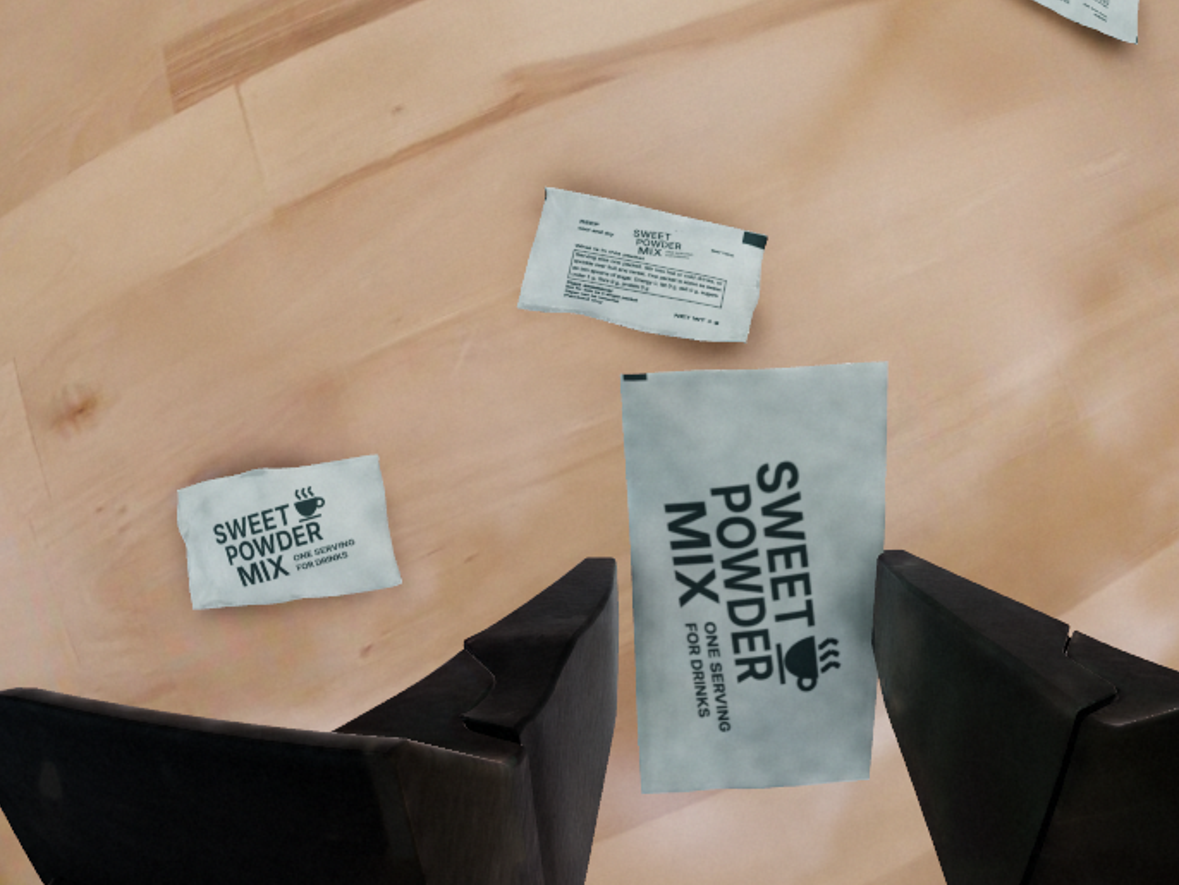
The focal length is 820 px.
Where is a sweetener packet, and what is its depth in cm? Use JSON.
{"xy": [758, 640], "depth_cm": 10.4}
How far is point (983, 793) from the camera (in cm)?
6.9
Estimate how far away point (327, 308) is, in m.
0.204
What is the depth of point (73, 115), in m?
0.204
